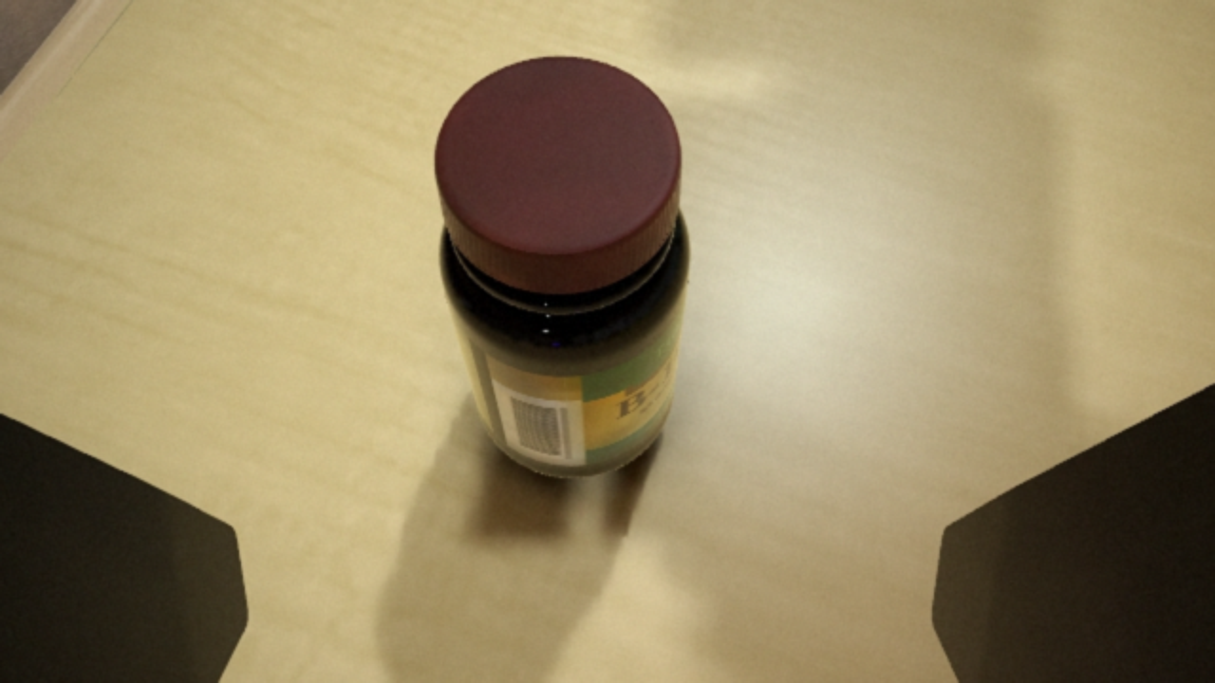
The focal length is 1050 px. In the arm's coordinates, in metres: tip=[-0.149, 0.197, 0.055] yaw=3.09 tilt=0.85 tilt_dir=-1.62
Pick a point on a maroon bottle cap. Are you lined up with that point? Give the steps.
Maroon bottle cap: at (589, 129)
Going straight down, the gripper lands: below the image
Offset right in the image ≈ -0.001 m
Offset up in the image ≈ 0.080 m
Image right, in the arm's axes = (cos(yaw), sin(yaw)) = (cos(3.09), sin(3.09)) = (-0.999, 0.052)
Image up, in the arm's axes = (-sin(yaw), cos(yaw)) = (-0.052, -0.999)
Move = offset right * image right + offset up * image up = -0.001 * (-0.999, 0.052) + 0.080 * (-0.052, -0.999) = (-0.003, -0.080) m
New position = tip + move = (-0.149, 0.197) + (-0.003, -0.080) = (-0.152, 0.117) m
Distance to move = sqrt((-0.003)^2 + (-0.080)^2) = 0.080 m
Lined up (within 0.02 m)? 0.080 >= 0.02, so no
